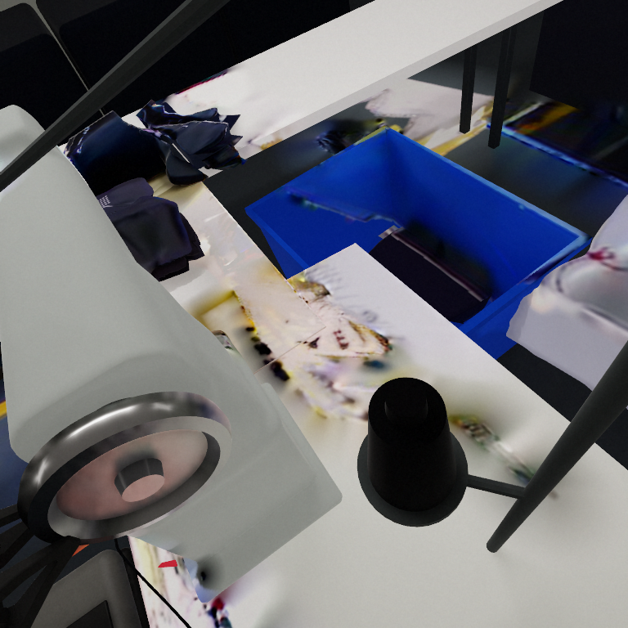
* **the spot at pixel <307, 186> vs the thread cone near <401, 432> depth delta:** 1.247 m
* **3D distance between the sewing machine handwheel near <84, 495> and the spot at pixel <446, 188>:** 1.411 m
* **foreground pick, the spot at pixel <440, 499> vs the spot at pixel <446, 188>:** the spot at pixel <440, 499>
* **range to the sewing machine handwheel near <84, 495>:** 0.284 m
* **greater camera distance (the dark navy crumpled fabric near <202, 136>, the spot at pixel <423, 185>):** the spot at pixel <423, 185>
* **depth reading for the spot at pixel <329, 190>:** 1.570 m
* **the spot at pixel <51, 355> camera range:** 0.305 m
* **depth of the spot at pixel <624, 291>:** 0.978 m
